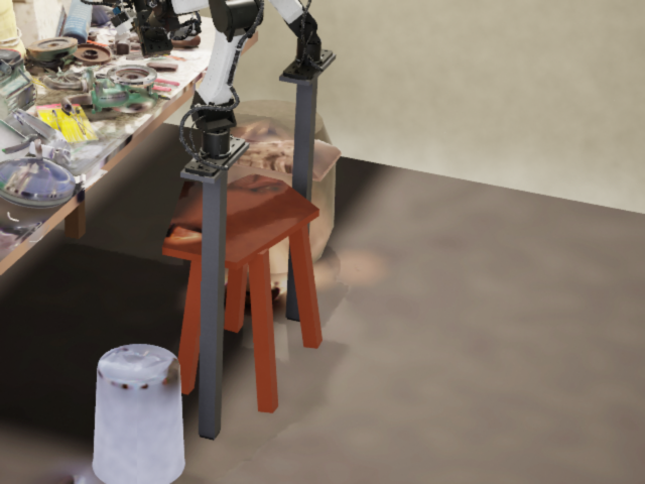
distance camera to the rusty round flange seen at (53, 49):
13 feet
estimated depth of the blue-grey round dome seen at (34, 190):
11 feet
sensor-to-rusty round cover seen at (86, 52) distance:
14 feet
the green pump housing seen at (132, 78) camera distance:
13 feet
